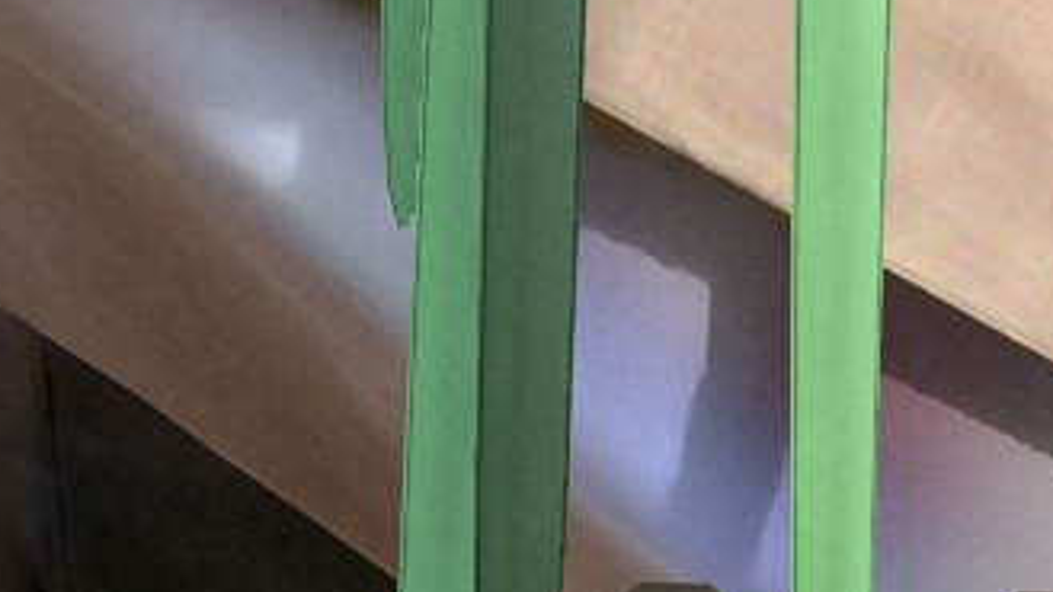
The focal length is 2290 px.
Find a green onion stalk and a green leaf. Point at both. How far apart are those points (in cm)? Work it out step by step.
Green onion stalk: pixel (484, 395), depth ≈ 12.7 cm
Green leaf: pixel (840, 305), depth ≈ 12.9 cm
Offset across the image ≈ 2.0 cm
Depth offset = 12.9 − 12.7 = 0.2 cm
Total distance = √(offset across the image² + depth offset²) = √(2.0² + 0.2²) = 2.0 cm
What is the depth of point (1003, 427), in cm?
14.0
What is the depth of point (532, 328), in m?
0.13
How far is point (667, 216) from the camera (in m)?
0.14
